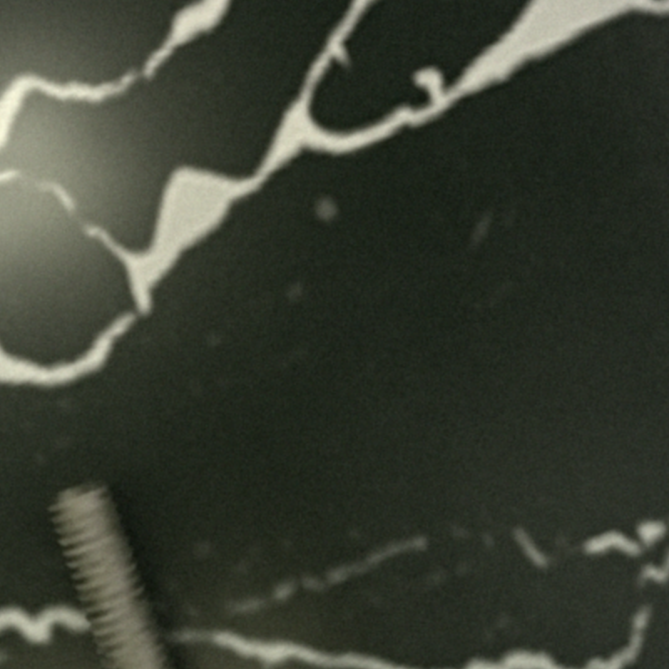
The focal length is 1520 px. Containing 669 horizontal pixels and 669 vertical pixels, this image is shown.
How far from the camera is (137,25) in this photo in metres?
0.133

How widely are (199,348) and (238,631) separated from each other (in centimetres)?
2.5

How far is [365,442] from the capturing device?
0.137 m

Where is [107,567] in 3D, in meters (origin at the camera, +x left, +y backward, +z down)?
(0.019, -0.129, 0.020)

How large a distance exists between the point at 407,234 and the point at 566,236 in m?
0.015

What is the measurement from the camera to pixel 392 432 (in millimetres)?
138

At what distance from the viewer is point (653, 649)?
142 mm

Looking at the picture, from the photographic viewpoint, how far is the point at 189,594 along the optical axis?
0.136 metres

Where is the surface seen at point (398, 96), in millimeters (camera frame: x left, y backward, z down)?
(-6, -137, -22)

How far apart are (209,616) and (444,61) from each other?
0.177ft

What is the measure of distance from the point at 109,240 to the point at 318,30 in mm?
27

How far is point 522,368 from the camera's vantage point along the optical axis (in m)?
0.139

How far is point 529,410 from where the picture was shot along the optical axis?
5.49 inches

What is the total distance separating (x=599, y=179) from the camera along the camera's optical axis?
140 millimetres
